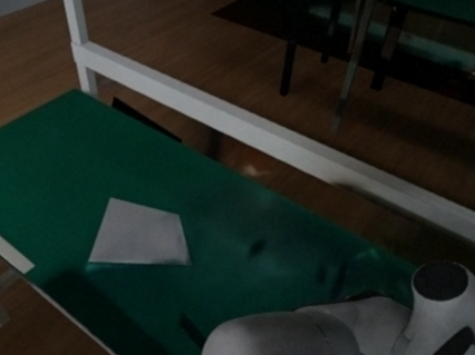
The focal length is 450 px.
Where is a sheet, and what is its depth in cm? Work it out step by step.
Position in the image: (115, 235)
Edges: (99, 229), (183, 233)
Size in the image = sqrt((183 - 99)^2 + (233 - 229)^2) = 84 px
Real size ≈ 19.4 cm
Distance = focal length * real size / size in the image = 450 * 19.4 / 84 = 103.9 cm
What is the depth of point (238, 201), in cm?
110.3
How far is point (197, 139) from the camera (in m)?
2.442
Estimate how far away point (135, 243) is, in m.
1.001
